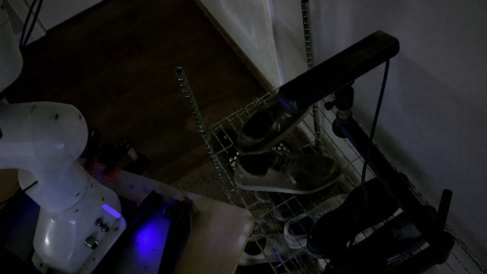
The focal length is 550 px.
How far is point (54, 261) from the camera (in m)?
1.122
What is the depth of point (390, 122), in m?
1.471
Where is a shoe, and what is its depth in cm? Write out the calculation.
Position in the image: (263, 177)
Edges: (234, 167), (341, 175)
Size in pixels = sqrt((341 - 234)^2 + (175 - 167)^2) = 107 px
Real size ≈ 28.4 cm
Distance = focal length * real size / size in pixels = 550 * 28.4 / 107 = 146.0 cm
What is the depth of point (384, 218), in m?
1.405
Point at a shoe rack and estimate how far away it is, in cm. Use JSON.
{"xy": [207, 140], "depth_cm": 165.8}
